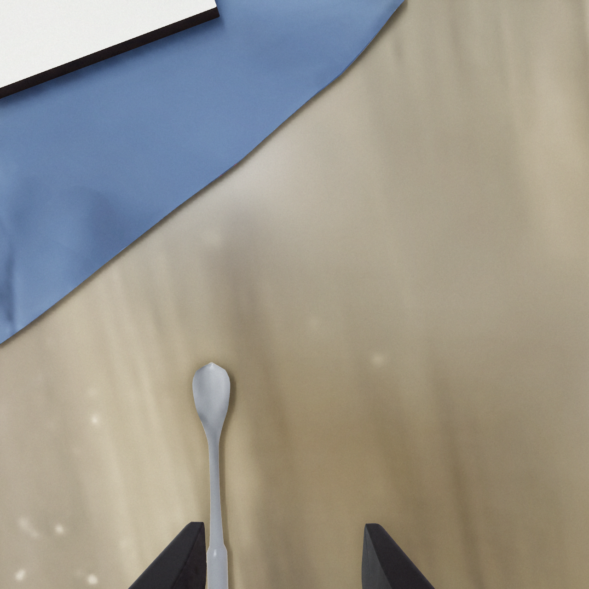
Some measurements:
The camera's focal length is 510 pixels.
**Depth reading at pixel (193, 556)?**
9.0 centimeters.

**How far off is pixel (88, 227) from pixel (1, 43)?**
4.5 centimeters.

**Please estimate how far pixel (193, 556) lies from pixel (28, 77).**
10.9 centimeters.

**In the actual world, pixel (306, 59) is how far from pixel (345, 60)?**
0.9 centimeters.

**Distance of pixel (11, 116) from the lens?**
12.3 centimeters.

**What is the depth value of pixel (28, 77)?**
11.7 centimeters.

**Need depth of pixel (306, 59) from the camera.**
12.2 centimeters.

